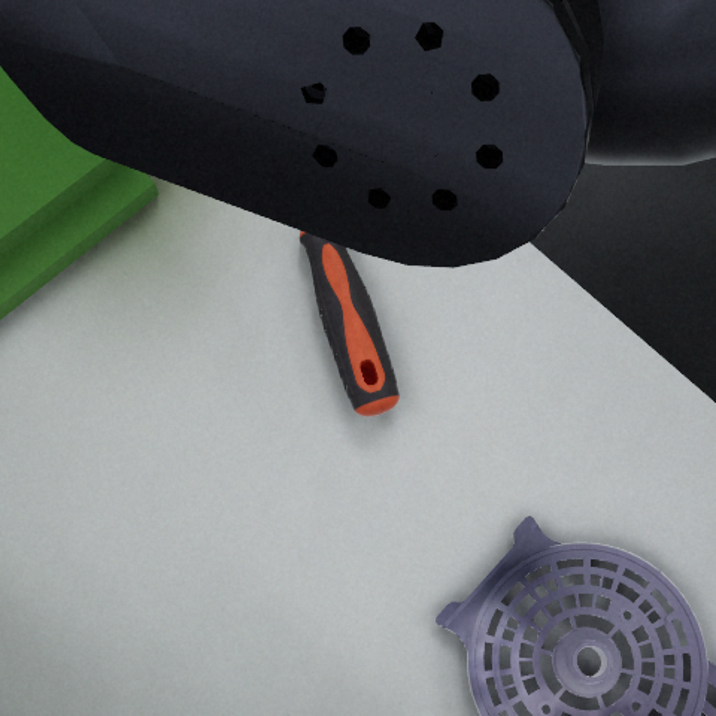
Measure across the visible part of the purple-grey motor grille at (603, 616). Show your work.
Physical size ~ 12.4 cm
Endpoints: (438, 616), (694, 616)
Apparent size = 694 - 438 = 256 px
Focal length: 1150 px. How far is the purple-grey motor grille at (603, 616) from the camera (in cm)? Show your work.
Distance from the camera = focal length * physical size / apparent size = 1150 * 12.4 / 256 = 55.7 cm
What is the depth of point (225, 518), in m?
0.58
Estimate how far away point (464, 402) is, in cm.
59.3
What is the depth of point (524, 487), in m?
0.59
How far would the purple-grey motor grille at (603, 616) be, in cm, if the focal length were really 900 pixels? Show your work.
Distance from the camera = focal length * physical size / apparent size = 900 * 12.4 / 256 = 43.6 cm
